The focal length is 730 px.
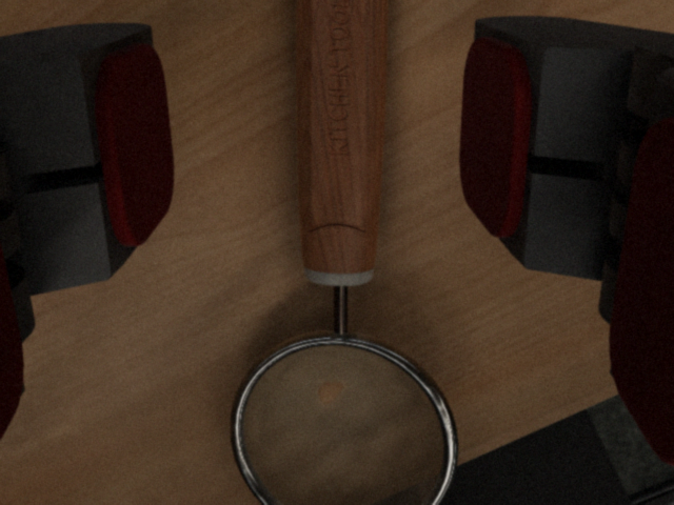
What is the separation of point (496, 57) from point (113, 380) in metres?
0.173

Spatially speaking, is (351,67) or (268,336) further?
(268,336)

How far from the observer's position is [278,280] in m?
0.225

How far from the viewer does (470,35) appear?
0.197 metres

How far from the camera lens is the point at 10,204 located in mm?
99

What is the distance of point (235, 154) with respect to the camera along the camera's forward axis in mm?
209

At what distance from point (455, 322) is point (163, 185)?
126 mm

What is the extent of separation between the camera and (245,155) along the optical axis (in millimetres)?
209

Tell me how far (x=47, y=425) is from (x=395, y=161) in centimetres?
14.5

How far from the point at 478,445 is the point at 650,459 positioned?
893 millimetres

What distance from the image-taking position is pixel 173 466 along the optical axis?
25.2 cm

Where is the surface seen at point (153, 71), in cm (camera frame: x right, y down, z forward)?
(-3.2, -3.1, 12.6)

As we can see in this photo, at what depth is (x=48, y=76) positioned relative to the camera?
100 mm

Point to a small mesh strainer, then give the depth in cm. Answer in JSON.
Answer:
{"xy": [371, 459], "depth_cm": 24.0}

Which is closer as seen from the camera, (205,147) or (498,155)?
(498,155)

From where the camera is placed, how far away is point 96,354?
0.768 ft

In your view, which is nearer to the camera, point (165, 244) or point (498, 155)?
point (498, 155)

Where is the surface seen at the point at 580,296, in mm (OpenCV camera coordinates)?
(76, 14, 230)
